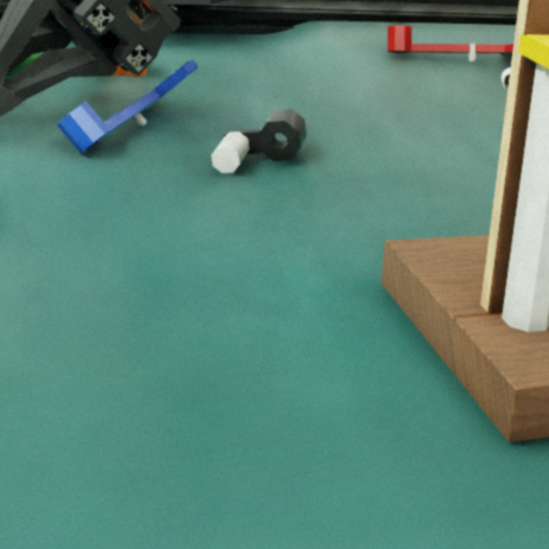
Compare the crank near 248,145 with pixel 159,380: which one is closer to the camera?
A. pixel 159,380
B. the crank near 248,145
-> A
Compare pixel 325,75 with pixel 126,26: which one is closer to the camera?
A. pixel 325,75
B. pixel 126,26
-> B
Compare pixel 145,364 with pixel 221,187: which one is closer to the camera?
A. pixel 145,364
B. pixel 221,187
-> A
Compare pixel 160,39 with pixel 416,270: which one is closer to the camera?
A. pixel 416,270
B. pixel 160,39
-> A
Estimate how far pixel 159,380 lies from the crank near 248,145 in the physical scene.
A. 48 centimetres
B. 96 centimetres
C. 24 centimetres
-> C
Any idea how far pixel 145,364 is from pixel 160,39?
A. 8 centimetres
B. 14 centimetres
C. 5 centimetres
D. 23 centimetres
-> D
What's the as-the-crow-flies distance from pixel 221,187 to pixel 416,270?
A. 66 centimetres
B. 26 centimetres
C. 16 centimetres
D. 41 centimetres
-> C
